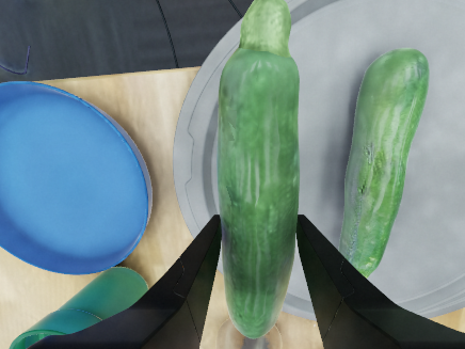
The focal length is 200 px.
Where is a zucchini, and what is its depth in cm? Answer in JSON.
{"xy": [249, 85], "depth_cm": 8.1}
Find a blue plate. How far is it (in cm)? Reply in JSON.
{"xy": [48, 203], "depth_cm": 20.8}
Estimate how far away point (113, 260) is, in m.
0.205
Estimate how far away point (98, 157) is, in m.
0.192
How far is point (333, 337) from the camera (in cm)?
7.6
